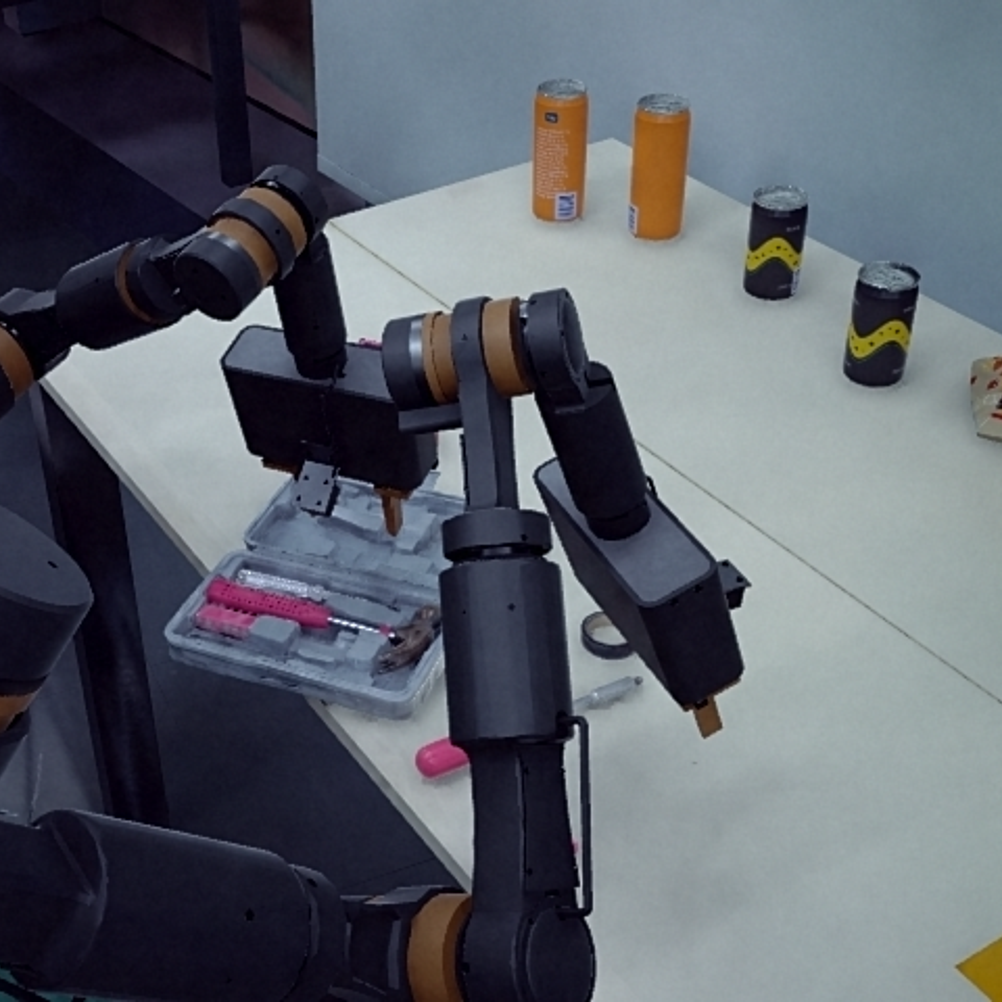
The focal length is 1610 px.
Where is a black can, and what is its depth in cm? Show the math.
Position in the image: (879, 282)
Edges: (870, 388), (891, 261)
Size in pixels = sqrt((891 - 870)^2 + (388 - 261)^2) = 129 px
True size ≈ 11.3 cm
Depth = focal length * true size / size in pixels = 1610 * 11.3 / 129 = 141.0 cm
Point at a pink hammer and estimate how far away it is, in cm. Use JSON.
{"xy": [226, 591], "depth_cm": 121.4}
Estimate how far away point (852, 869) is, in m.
0.987
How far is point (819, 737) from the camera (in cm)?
108.2
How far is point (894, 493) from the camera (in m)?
1.307
